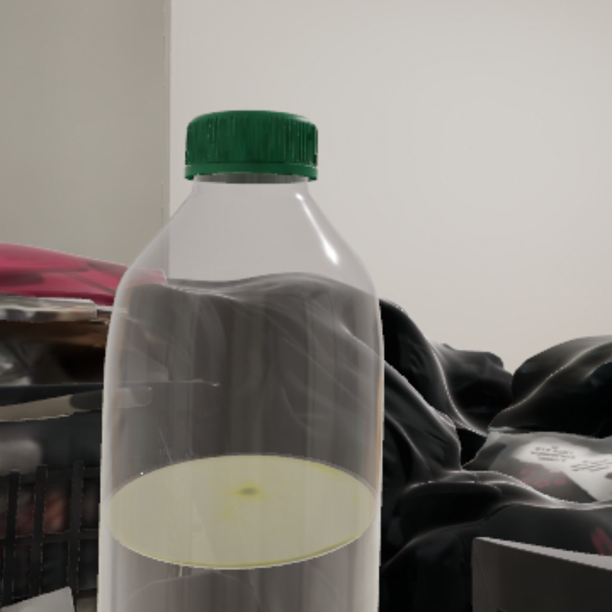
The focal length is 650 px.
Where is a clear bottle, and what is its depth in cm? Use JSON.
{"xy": [284, 296], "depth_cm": 17.1}
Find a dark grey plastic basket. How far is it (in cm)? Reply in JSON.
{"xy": [56, 604], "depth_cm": 32.7}
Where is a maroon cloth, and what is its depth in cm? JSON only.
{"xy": [29, 264], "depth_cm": 46.0}
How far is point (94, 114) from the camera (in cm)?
169.2
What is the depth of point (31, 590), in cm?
34.7
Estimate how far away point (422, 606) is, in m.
0.275
